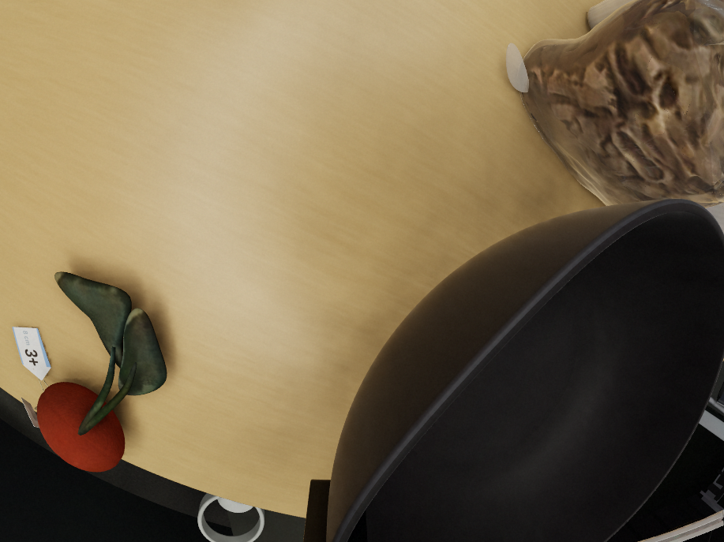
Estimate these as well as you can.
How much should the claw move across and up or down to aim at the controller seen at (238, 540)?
14.9 centimeters left, 37.5 centimeters down

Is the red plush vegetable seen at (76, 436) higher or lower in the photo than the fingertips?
higher

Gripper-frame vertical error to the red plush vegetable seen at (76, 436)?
8.5 centimeters down

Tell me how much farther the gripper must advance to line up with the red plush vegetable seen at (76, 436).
8.2 centimeters

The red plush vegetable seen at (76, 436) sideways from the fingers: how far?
19.9 centimeters left

